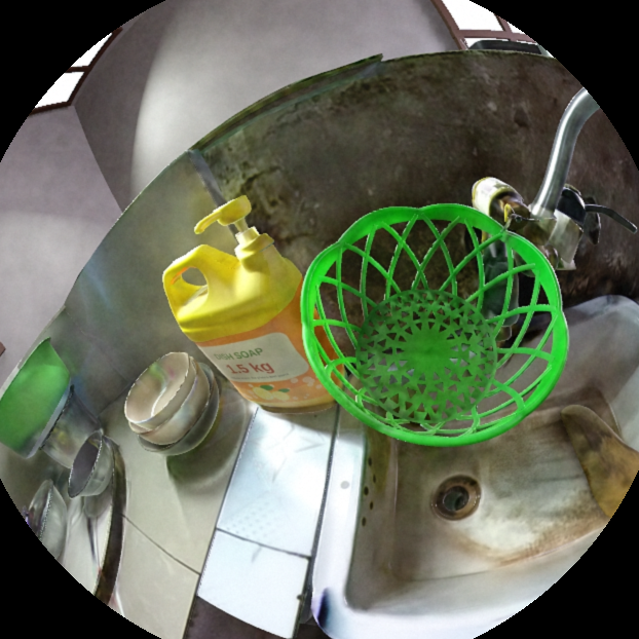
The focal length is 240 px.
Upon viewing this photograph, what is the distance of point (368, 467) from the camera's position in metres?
0.232

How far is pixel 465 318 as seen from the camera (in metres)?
0.179

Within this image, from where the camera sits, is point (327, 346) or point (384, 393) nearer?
point (384, 393)

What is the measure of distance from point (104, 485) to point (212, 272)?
461 millimetres

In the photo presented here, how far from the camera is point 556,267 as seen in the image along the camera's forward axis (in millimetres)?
140

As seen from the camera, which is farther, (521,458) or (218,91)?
(218,91)

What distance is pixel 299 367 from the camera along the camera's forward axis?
0.238m

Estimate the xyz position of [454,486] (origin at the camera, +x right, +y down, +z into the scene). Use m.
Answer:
(0.205, 0.252, 0.269)

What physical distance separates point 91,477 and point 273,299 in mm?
456

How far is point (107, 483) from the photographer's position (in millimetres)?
255

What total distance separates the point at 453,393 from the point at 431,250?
11.0 cm

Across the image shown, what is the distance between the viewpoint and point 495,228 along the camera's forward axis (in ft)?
0.414

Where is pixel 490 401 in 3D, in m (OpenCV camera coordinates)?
(0.263, 0.125, 0.296)

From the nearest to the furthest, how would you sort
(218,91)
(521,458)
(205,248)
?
(205,248) < (521,458) < (218,91)

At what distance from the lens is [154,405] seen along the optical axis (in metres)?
0.321

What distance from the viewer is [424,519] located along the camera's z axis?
0.243m

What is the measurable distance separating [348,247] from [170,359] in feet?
1.152
